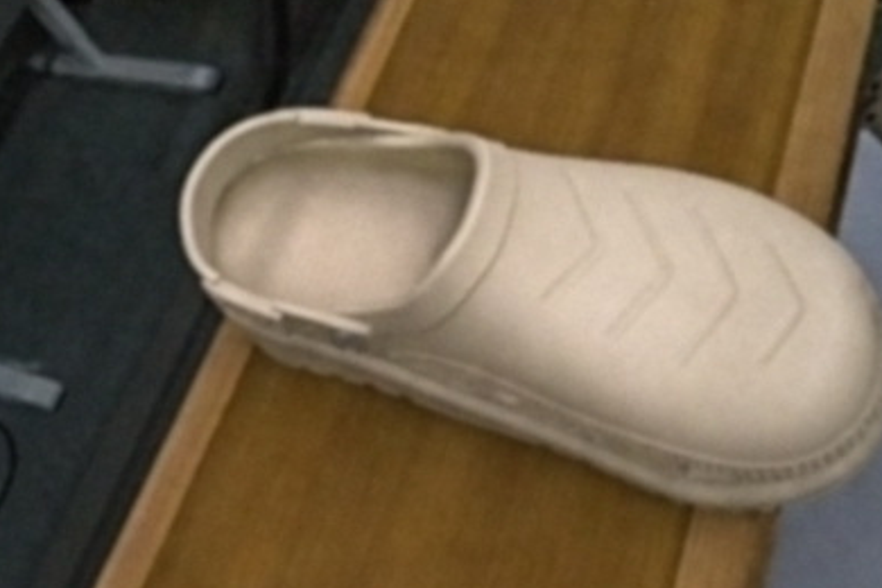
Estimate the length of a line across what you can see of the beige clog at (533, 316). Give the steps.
Actual size ≈ 10.2 cm
Edge pixels: (494, 429), (589, 160)
Size in pixels = sqrt((589 - 494)^2 + (429 - 160)^2) = 285 px
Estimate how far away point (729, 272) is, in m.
0.295
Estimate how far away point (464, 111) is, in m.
0.443
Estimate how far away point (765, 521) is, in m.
0.481
